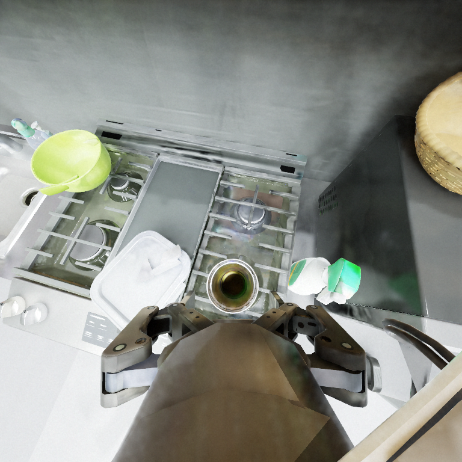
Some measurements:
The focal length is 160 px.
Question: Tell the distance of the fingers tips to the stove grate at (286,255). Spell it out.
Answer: twenty-nine centimetres

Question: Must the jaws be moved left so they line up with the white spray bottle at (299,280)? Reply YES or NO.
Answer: NO

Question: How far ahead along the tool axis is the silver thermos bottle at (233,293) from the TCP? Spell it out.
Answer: twenty centimetres

